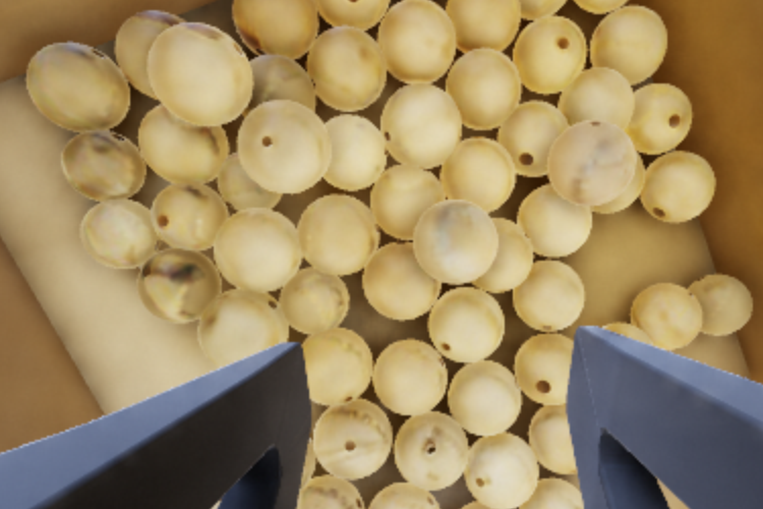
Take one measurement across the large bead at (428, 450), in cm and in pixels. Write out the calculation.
Actual size ~ 2.7 cm
Edge pixels: (394, 450), (467, 450)
Size in pixels = 467 - 394 = 73 px
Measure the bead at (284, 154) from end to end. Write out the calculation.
Actual size ~ 2.8 cm
Edge pixels: (284, 99), (284, 192)
Size in pixels = 192 - 99 = 93 px
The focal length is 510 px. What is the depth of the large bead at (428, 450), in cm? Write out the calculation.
Depth = focal length * actual size / size in pixels = 510 * 2.7 / 73 = 18.9 cm
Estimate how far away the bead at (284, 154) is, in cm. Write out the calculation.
Depth = focal length * actual size / size in pixels = 510 * 2.8 / 93 = 15.4 cm
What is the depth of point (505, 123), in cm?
19.4
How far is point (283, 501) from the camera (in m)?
0.063
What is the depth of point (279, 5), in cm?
16.7
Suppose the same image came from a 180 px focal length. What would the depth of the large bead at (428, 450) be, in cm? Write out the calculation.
Depth = focal length * actual size / size in pixels = 180 * 2.7 / 73 = 6.7 cm
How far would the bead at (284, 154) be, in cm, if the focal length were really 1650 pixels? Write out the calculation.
Depth = focal length * actual size / size in pixels = 1650 * 2.8 / 93 = 49.7 cm
